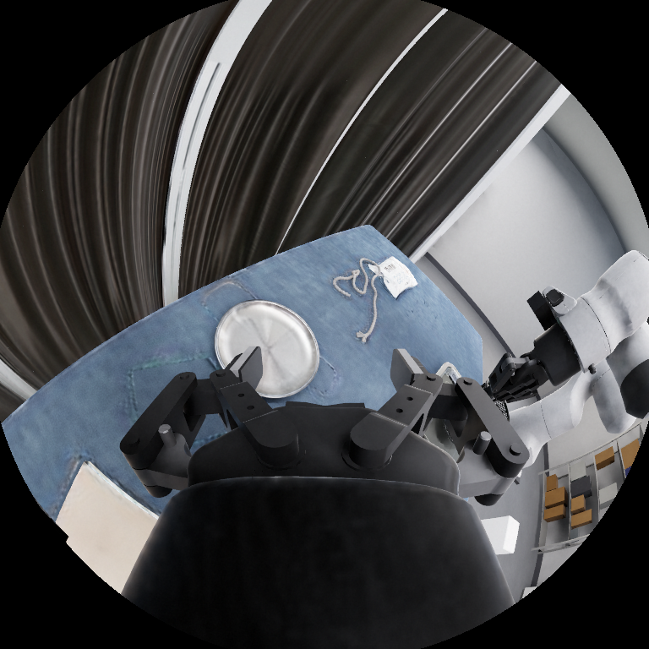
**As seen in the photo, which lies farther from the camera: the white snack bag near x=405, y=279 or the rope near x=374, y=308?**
white snack bag

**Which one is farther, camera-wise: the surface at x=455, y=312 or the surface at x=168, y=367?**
surface at x=455, y=312

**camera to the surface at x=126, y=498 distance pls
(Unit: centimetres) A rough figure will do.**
11

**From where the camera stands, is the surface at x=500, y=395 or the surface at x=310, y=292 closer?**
surface at x=500, y=395

